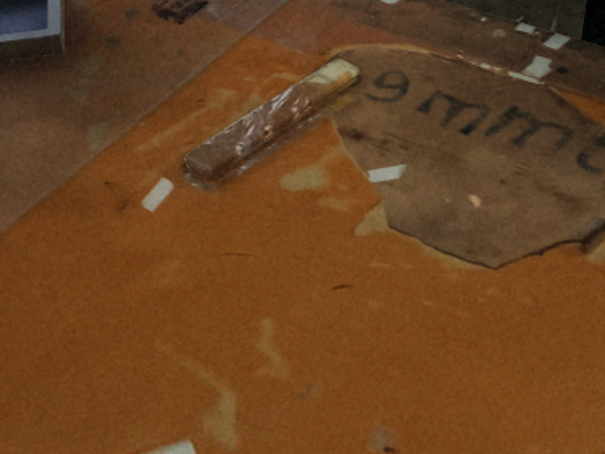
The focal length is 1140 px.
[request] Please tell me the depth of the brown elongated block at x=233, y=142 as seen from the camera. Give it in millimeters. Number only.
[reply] 728
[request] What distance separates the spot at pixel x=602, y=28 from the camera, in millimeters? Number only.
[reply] 1059
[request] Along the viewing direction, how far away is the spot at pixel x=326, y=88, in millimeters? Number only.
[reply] 765
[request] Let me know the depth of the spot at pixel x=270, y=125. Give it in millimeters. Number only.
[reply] 739
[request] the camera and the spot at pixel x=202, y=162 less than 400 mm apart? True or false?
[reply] False.
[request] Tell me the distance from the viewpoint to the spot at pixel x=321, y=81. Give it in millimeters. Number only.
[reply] 770
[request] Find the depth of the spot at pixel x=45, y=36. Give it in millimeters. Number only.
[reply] 809
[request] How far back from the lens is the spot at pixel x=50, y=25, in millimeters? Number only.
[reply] 819
